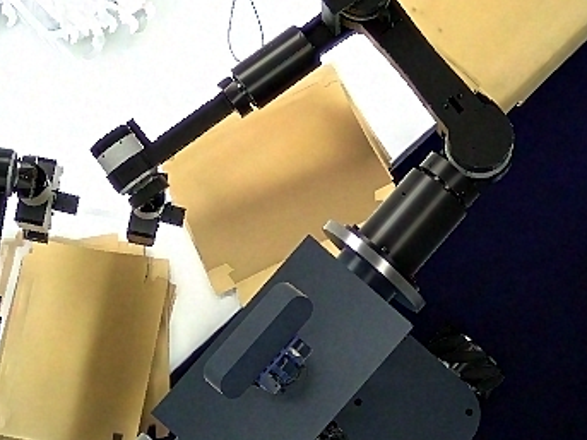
distance from camera to the brown sheet @ (x=91, y=362) in metres? Number only. -> 3.96
Along the viewing direction, how far away is the spot at pixel (x=368, y=274) in metres? Number only. -> 3.44
How far is the spot at pixel (x=17, y=386) to the brown sheet @ (x=91, y=362) in metres? Number only. -> 0.11
